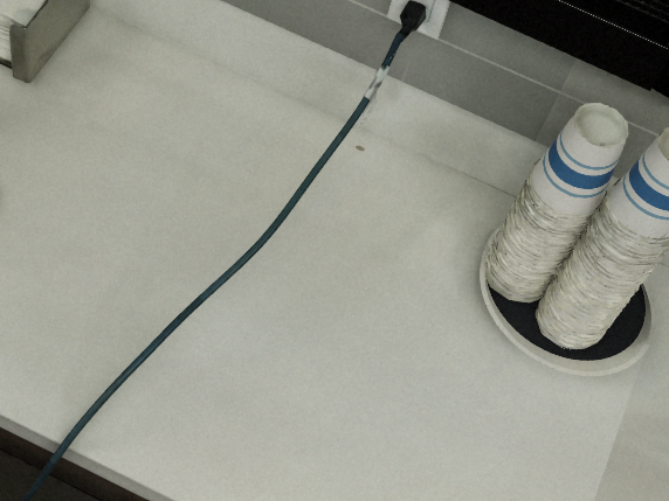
What depth would a depth sensor at the camera report for the metal napkin holder at 26,57, in meters?
about 1.61 m
does pixel 166,484 sit further than 3 m away from the lens
no
depth from camera for the tall paper cup stacks at 569,179
[meters]
about 1.37 m
How far is pixel 454,385 from where the picture was taken, in meters?
about 1.53 m
Checking: how far is the tray at 609,354 from my camera right now, in meters?
about 1.55 m
Please determine how far apart the tall paper cup stacks at 569,179 and the metal napkin holder at 26,57 are. [meters]
about 0.72 m
What is the true 3D distance from the tray at 609,354 to pixel 397,348, in meters?
about 0.27 m
